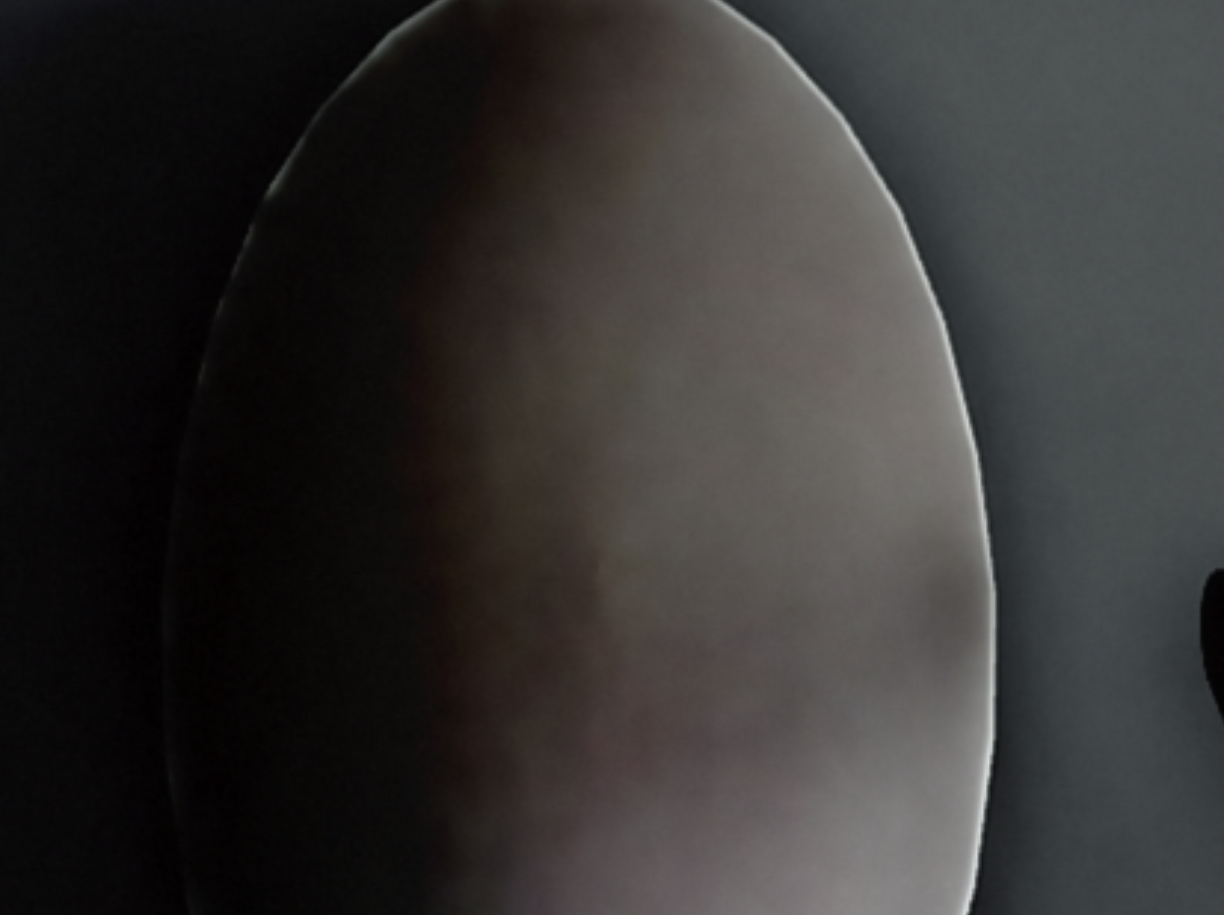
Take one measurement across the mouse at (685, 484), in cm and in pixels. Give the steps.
Real size ≈ 5.4 cm
Endpoints: (174, 484), (980, 484)
Size in pixels = 980 - 174 = 806 px
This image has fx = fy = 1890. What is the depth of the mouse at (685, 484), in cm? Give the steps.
Distance from the camera = focal length * real size / size in pixels = 1890 * 5.4 / 806 = 12.7 cm
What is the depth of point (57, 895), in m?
0.140
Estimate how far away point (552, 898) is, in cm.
11.0
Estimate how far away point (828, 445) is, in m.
0.120
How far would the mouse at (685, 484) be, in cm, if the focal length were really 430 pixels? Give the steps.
Distance from the camera = focal length * real size / size in pixels = 430 * 5.4 / 806 = 2.9 cm
